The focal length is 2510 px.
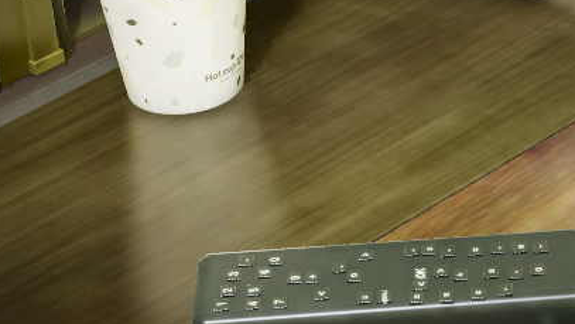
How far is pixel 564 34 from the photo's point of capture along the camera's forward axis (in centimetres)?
125.2

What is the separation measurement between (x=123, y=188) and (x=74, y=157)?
0.042 meters

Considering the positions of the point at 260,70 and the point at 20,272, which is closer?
the point at 20,272

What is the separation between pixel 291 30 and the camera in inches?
50.68

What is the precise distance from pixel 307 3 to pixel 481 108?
0.152 metres

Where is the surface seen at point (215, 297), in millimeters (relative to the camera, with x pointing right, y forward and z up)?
(-30, 1037, -56)

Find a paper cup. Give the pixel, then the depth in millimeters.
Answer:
(161, 37), 1194 millimeters

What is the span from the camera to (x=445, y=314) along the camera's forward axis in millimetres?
1018

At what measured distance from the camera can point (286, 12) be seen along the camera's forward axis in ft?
4.285

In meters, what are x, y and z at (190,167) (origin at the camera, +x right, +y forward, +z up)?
(-0.046, 1.178, -0.003)

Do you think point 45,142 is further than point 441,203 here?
Yes

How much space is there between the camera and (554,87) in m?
1.207

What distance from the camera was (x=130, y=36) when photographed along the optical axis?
120.1 cm

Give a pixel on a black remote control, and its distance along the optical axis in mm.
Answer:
(314, 290), 1034 mm

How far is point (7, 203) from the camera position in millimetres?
1168

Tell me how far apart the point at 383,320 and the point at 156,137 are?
0.738ft

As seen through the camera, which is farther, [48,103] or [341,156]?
[48,103]

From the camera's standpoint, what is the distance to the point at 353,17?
4.240ft

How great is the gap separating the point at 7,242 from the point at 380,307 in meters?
0.203
